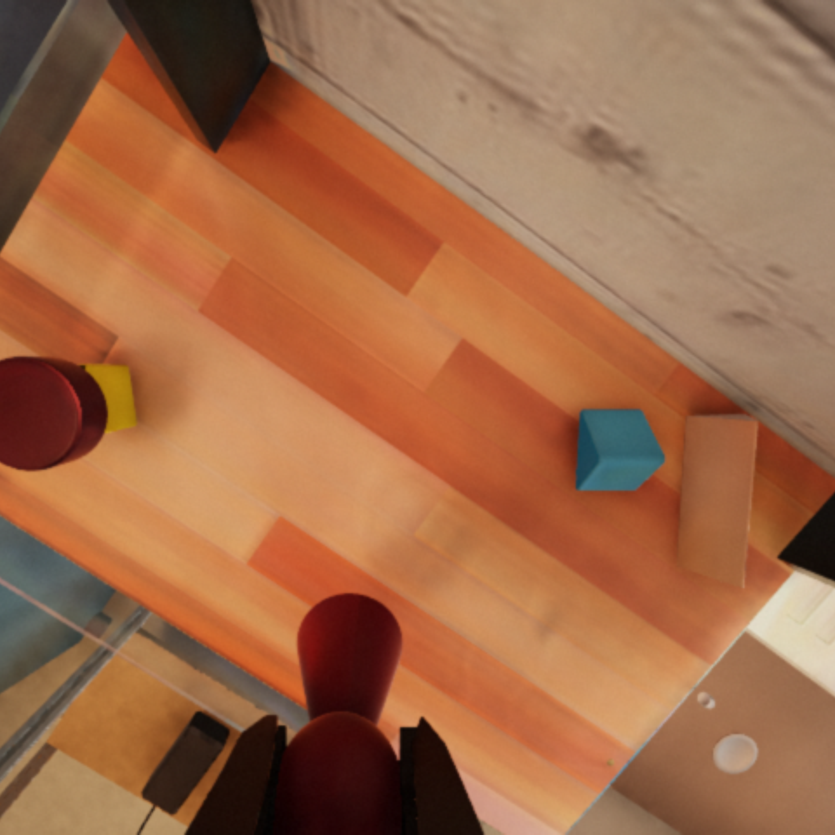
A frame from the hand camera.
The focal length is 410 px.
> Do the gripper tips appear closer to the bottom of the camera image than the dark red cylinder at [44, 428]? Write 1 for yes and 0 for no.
1
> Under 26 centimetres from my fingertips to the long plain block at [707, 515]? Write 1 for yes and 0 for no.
1
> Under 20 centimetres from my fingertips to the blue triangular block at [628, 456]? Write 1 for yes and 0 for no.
1
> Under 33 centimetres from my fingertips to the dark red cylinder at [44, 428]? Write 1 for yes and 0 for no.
1
